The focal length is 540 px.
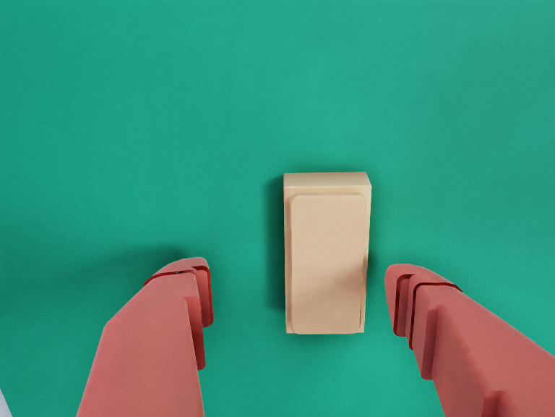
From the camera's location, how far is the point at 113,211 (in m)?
0.108

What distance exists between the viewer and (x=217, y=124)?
10.1 centimetres

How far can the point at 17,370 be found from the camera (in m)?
0.124

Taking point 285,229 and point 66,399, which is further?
point 66,399

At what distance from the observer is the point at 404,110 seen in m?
0.100

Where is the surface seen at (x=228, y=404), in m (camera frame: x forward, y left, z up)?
(0.128, 0.011, -0.046)

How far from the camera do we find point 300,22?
3.68 inches

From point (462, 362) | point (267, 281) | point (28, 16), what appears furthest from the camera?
point (267, 281)

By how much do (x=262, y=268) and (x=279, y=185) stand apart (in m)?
0.019

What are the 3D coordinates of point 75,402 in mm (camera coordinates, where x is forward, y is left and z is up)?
(128, 47, -46)

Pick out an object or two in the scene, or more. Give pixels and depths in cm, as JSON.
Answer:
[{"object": "beige toy brick", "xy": [341, 211], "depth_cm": 9.7}]

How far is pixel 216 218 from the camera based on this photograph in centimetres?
10.9

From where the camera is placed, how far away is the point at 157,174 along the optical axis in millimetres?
105

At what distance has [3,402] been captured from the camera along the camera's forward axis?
138 mm

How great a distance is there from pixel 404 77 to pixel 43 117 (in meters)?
0.066

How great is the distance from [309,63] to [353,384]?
7.3 centimetres

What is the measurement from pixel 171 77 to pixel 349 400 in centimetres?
8.2

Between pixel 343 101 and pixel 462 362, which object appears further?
pixel 343 101
